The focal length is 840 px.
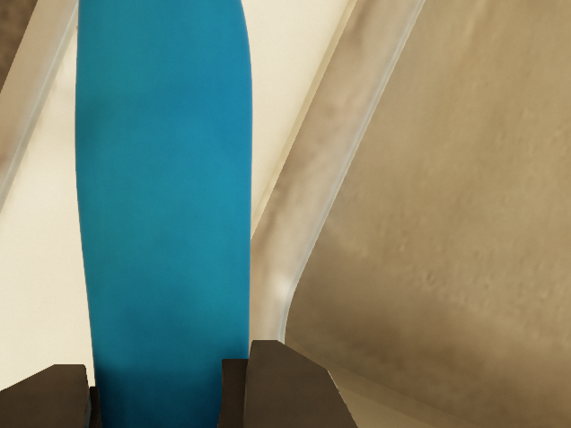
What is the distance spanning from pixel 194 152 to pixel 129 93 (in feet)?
0.03

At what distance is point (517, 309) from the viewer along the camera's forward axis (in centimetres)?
24.9

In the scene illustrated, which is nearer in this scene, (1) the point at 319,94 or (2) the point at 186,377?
(2) the point at 186,377

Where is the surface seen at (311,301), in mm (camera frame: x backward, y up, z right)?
(-245, -26, 8)

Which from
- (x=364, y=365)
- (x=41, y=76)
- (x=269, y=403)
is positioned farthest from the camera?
(x=364, y=365)

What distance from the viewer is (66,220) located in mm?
174

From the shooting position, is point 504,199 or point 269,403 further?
point 504,199

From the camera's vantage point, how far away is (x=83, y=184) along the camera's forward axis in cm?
9.7

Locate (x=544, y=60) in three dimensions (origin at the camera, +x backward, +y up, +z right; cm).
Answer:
(-24.7, 4.3, 7.3)

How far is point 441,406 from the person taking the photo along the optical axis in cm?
24.6

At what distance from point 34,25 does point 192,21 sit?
3.03 inches

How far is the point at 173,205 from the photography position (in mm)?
97

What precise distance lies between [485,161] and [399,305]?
1.87 inches

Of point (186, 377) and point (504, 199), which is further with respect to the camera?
point (504, 199)

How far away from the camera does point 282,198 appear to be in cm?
17.3

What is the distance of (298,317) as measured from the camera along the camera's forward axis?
244 millimetres

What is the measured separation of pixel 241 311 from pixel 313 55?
0.09 metres

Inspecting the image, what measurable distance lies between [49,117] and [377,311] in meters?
0.12

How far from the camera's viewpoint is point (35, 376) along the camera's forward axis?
93mm

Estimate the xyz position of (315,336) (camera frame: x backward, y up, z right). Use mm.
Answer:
(-244, -35, 9)

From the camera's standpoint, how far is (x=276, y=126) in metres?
0.18

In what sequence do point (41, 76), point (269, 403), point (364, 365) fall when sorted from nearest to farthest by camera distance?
1. point (269, 403)
2. point (41, 76)
3. point (364, 365)
